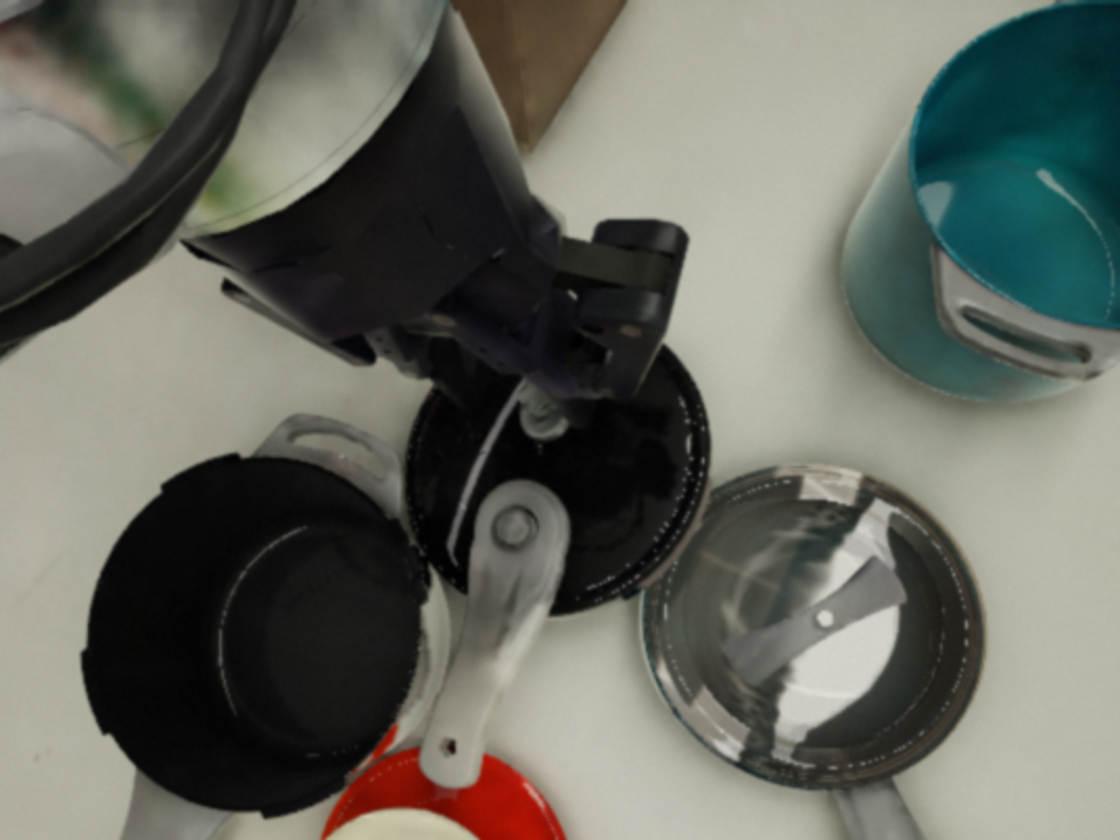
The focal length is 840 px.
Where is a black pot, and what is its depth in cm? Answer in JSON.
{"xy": [224, 596], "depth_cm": 35.7}
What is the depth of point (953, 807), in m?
0.305
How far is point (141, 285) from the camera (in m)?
0.396
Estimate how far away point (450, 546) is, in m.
0.328
